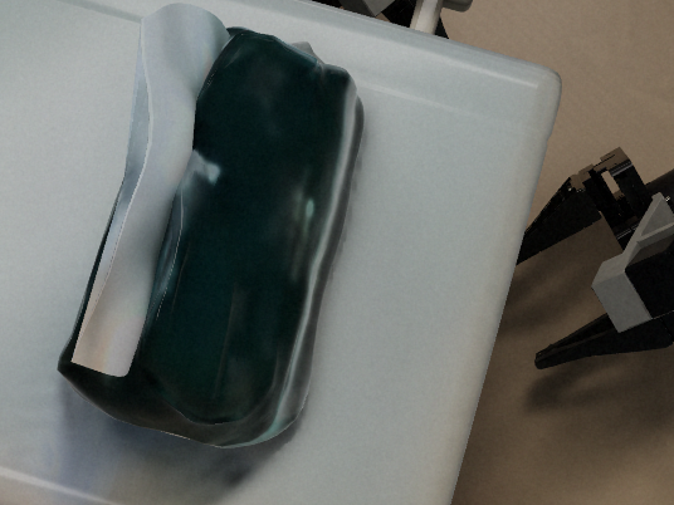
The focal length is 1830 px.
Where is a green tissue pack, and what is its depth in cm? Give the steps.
Location: (223, 111)
Opposite edges: (169, 433), (266, 34)
Span in pixels = √((266 - 169)² + (433 - 34)²) = 411 px
Physical span ≈ 16.3 cm
Distance from the camera = focal length × physical span / span in pixels = 1830 × 16.3 / 411 = 72.6 cm
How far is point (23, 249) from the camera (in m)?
0.786
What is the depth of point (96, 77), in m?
0.802
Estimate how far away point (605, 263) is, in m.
0.927
